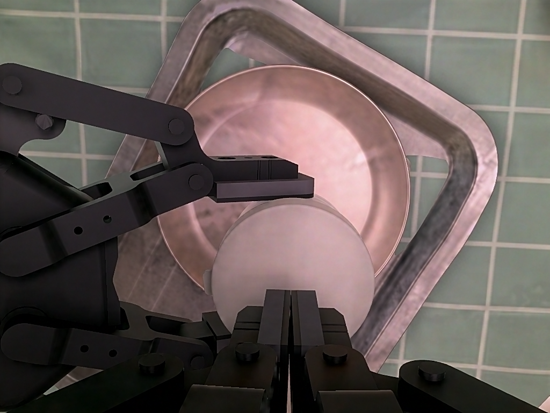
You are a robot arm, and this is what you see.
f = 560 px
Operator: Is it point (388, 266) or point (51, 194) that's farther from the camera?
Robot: Point (388, 266)
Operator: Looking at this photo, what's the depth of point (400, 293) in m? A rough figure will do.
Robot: 0.32 metres
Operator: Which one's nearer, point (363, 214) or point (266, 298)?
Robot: Point (266, 298)
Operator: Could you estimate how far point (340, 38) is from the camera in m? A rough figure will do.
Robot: 0.28 metres
